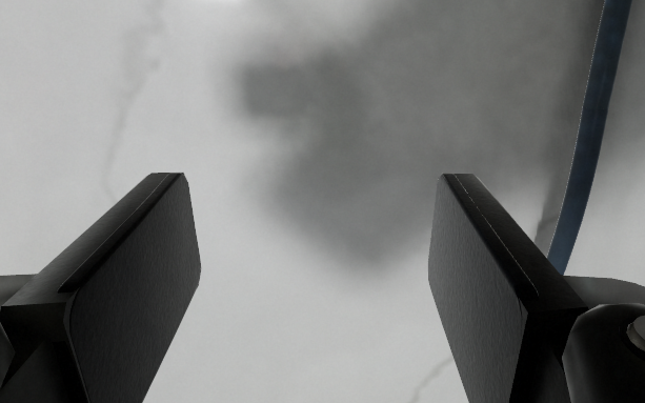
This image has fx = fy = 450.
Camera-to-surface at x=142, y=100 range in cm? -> 18.5 cm
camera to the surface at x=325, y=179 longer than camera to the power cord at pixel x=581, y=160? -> yes
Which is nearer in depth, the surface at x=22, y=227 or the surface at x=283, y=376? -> the surface at x=22, y=227
